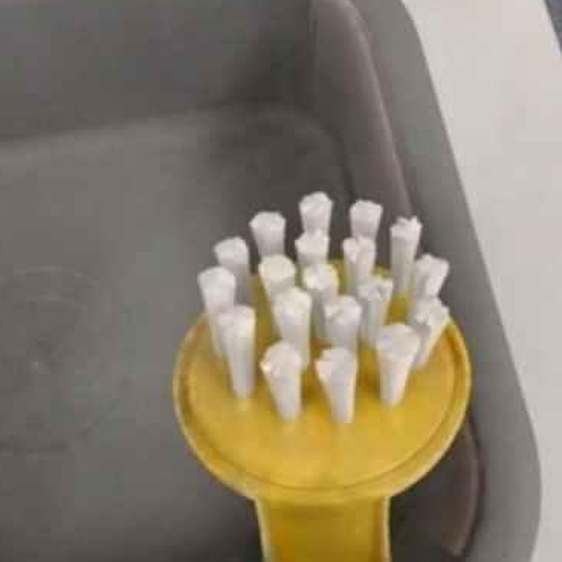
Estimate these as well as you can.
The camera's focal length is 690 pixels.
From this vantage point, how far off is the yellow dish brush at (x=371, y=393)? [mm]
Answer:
91
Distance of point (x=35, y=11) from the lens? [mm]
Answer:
177
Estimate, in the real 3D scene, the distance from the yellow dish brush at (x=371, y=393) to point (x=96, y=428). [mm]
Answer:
140
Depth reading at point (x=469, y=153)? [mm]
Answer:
161
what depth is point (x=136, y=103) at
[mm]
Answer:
221
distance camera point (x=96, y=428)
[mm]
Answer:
211
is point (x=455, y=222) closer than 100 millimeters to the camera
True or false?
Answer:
False
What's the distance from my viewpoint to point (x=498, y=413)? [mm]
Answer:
140
